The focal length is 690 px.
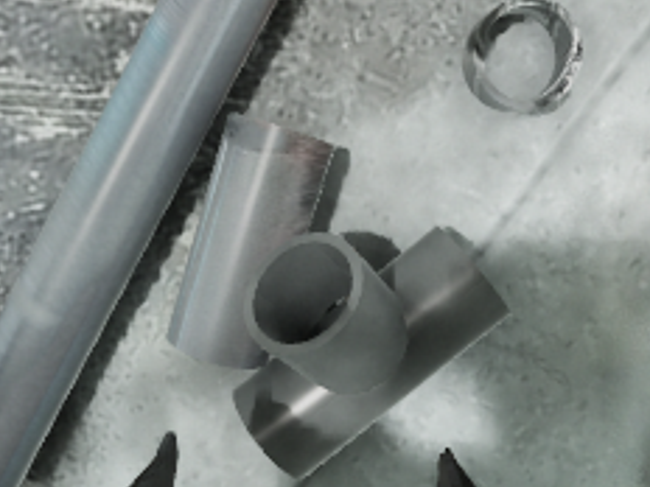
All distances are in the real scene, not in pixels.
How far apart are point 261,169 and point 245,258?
0.76 inches

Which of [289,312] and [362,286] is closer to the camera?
[362,286]

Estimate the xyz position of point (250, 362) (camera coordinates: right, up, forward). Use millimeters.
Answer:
(-17, -27, 154)

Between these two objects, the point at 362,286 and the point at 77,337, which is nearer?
the point at 362,286

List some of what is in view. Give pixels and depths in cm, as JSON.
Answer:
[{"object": "grey pipe ring", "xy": [567, 48], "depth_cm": 16.1}, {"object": "short grey straight pipe", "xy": [281, 191], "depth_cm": 14.7}, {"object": "long grey pipe", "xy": [60, 286], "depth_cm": 15.0}, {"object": "grey pipe tee fitting", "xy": [404, 337], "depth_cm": 14.7}]

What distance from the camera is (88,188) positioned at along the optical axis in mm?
148

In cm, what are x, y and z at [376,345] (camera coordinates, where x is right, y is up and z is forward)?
(1.1, -2.1, 13.8)

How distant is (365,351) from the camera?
0.448 ft

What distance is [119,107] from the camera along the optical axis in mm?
148

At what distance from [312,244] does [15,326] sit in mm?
68

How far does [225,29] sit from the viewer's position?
146 mm

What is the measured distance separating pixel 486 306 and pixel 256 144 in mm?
60

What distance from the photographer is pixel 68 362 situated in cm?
15.7

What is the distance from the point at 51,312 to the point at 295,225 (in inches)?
2.22

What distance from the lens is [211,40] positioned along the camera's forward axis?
14.6cm

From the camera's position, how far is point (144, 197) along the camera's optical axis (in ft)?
0.494

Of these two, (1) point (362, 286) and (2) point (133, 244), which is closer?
(1) point (362, 286)

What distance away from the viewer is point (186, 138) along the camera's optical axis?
15.1 centimetres
